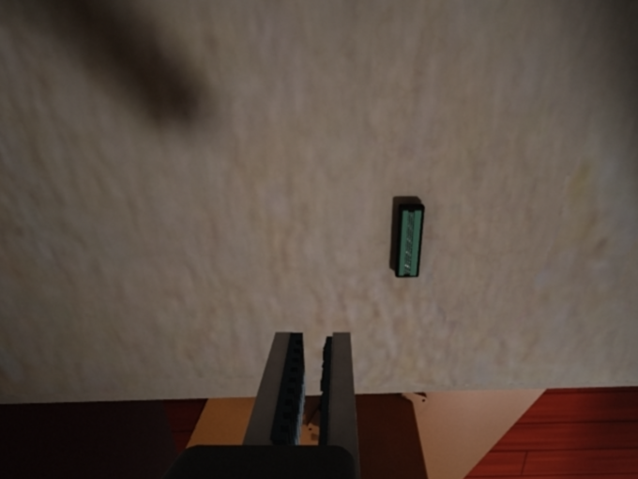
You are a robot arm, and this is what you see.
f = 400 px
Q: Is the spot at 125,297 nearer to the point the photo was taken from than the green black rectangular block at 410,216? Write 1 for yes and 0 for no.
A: 0
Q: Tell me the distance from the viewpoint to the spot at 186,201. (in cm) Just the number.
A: 20
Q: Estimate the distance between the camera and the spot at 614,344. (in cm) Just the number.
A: 22
